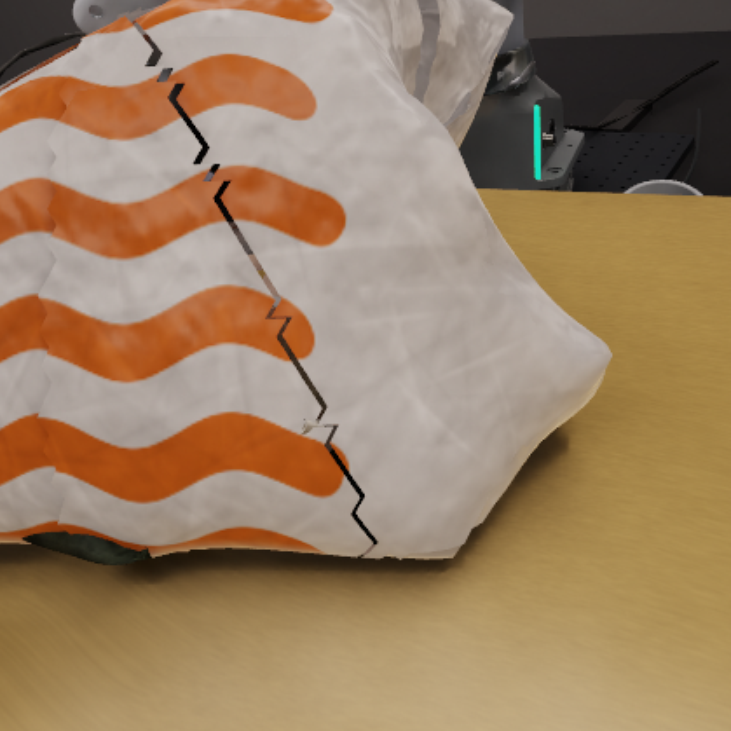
| the white plastic bag at (391, 273) camera depth | 0.30 meters. |
| the surface at (630, 203) camera depth | 0.60 meters. |
| the surface at (161, 567) camera depth | 0.35 meters. |
| the surface at (389, 325) camera depth | 0.30 meters. |
| the surface at (438, 635) camera depth | 0.30 meters. |
| the surface at (536, 32) camera depth | 2.09 meters. |
